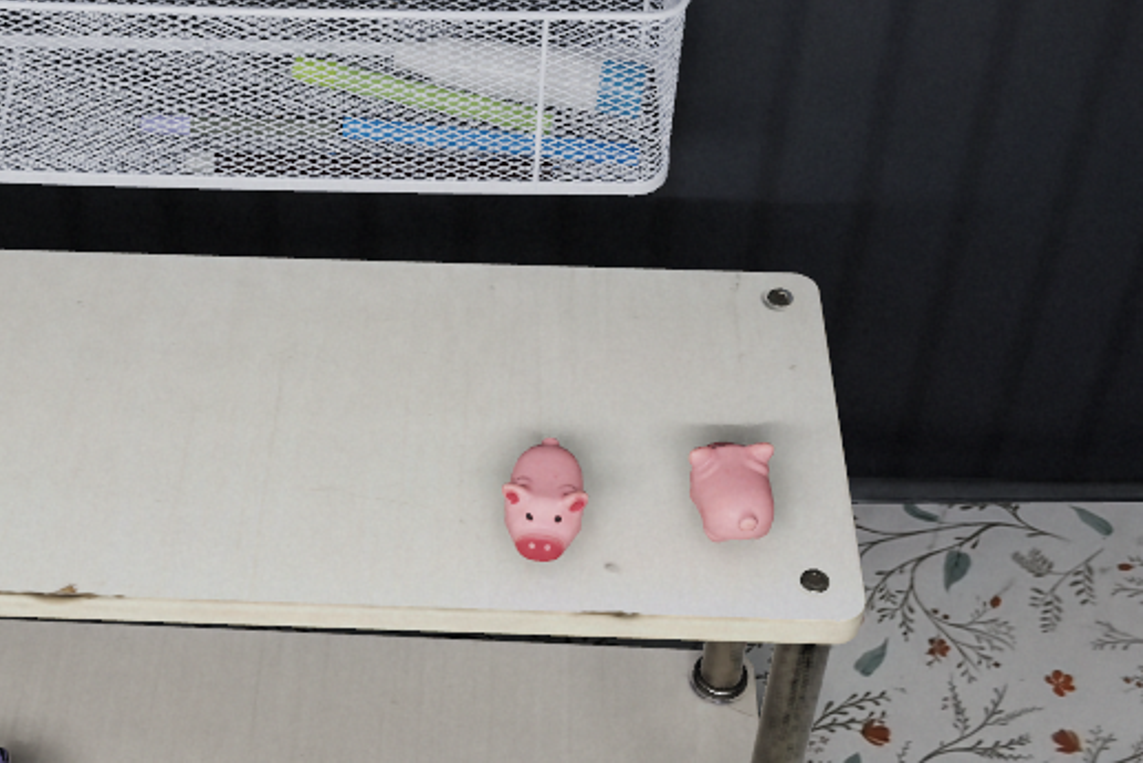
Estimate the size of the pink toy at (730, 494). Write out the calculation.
Actual size ≈ 3.9 cm
Opposite edges: (730, 442), (730, 539)
Size in pixels = 539 - 442 = 97 px
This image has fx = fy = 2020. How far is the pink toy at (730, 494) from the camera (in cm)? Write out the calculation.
Depth = focal length × actual size / size in pixels = 2020 × 3.9 / 97 = 81.2 cm
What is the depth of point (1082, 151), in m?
1.117
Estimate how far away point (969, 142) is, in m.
1.115
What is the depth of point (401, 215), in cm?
116.3
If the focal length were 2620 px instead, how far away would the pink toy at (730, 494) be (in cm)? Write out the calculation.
Depth = focal length × actual size / size in pixels = 2620 × 3.9 / 97 = 105.3 cm
